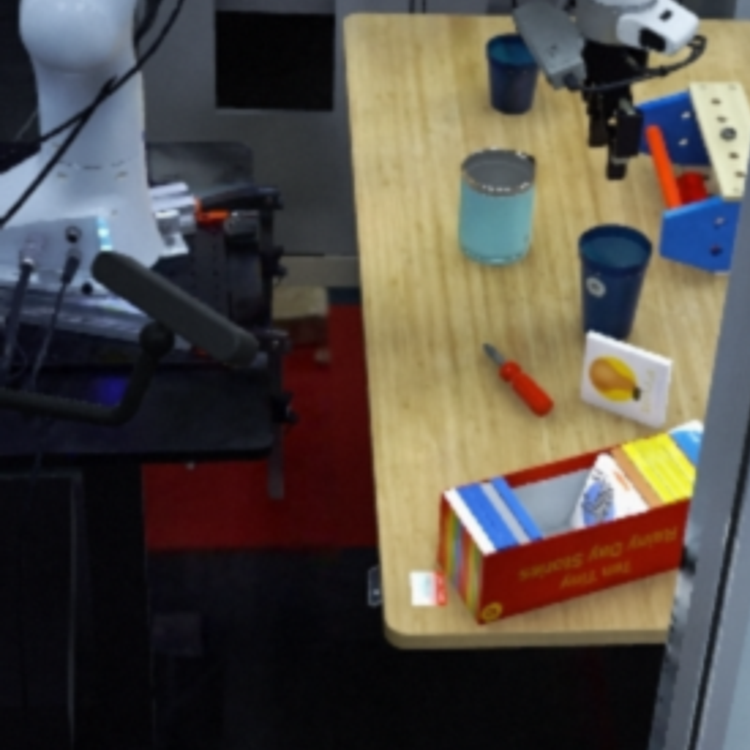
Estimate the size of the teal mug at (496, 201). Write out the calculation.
True size ~ 13.9 cm
Edge pixels: (492, 264), (500, 150)
Size in the image = sqrt((500 - 492)**2 + (264 - 150)**2) = 114 px
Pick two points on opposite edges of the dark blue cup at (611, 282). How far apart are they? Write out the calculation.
True size ~ 7.0 cm
Edge pixels: (581, 282), (642, 282)
Size in the image = 642 - 581 = 61 px
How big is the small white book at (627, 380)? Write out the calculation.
True size ~ 10.3 cm
Edge pixels: (583, 365), (667, 395)
Size in the image = sqrt((667 - 583)**2 + (395 - 365)**2) = 89 px
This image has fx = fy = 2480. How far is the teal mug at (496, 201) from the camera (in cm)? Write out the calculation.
Depth = focal length * true size / size in the image = 2480 * 13.9 / 114 = 302.4 cm
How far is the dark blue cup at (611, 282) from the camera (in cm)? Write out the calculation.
Depth = focal length * true size / size in the image = 2480 * 7.0 / 61 = 284.6 cm
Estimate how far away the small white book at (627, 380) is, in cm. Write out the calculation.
Depth = focal length * true size / size in the image = 2480 * 10.3 / 89 = 287.0 cm
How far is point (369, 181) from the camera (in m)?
3.095
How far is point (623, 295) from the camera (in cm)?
284.4
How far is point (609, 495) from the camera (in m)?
2.586
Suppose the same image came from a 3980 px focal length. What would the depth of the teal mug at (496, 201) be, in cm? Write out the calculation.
Depth = focal length * true size / size in the image = 3980 * 13.9 / 114 = 485.3 cm
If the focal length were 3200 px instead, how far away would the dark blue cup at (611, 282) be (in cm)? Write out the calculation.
Depth = focal length * true size / size in the image = 3200 * 7.0 / 61 = 367.2 cm
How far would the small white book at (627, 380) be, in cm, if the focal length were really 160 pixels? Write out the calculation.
Depth = focal length * true size / size in the image = 160 * 10.3 / 89 = 18.5 cm
